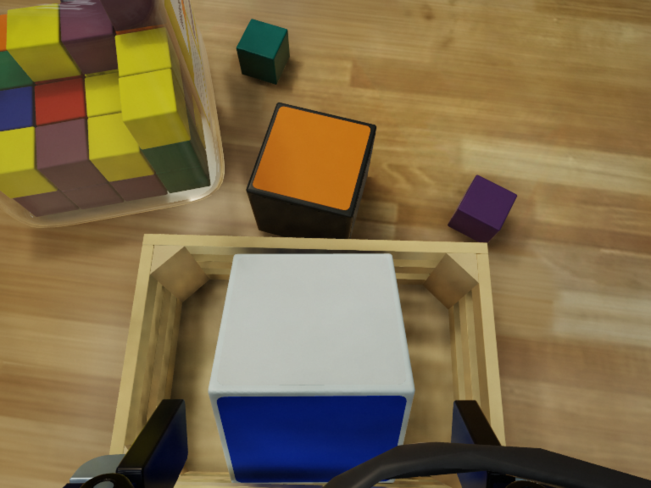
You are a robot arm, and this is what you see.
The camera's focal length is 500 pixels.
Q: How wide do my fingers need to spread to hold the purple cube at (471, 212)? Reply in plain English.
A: 26 millimeters, roughly.
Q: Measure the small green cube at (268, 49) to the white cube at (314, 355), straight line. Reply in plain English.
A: That's roughly 207 millimeters.
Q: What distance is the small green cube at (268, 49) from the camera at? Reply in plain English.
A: Roughly 307 millimeters from the viewpoint.
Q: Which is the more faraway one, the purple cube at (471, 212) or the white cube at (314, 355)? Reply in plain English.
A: The purple cube, I'd say.
